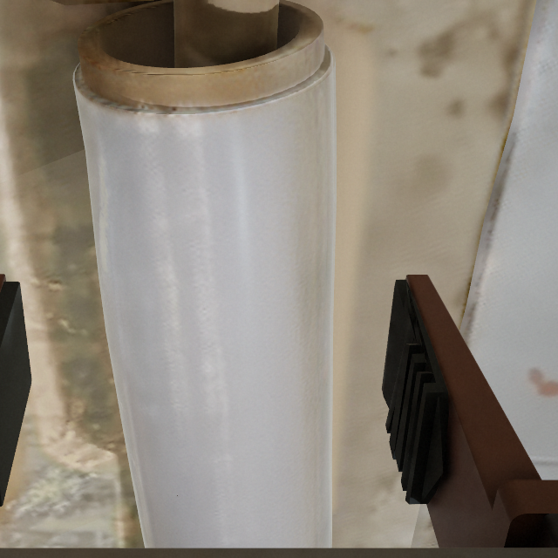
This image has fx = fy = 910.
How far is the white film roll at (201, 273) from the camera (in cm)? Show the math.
Real size ≈ 7.4 cm
Edge pixels: (98, 273), (334, 273)
Apparent size = 334 - 98 = 236 px
Distance from the camera = focal length · real size / apparent size = 910 · 7.4 / 236 = 28.5 cm
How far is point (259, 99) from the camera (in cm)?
23.8
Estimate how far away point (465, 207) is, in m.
0.333
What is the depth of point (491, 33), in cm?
29.8
